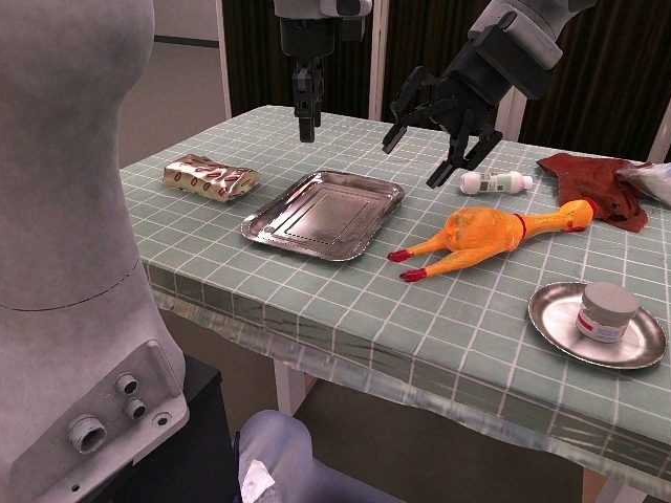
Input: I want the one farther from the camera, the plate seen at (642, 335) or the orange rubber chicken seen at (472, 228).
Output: the orange rubber chicken
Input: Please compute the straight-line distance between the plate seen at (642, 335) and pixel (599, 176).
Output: 398 millimetres
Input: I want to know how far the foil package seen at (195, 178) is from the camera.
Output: 802 millimetres
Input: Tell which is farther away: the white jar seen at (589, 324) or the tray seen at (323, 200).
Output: the tray
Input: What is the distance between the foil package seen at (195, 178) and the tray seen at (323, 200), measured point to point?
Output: 219 millimetres
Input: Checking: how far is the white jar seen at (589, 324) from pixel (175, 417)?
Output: 430 millimetres
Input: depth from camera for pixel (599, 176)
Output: 833 millimetres
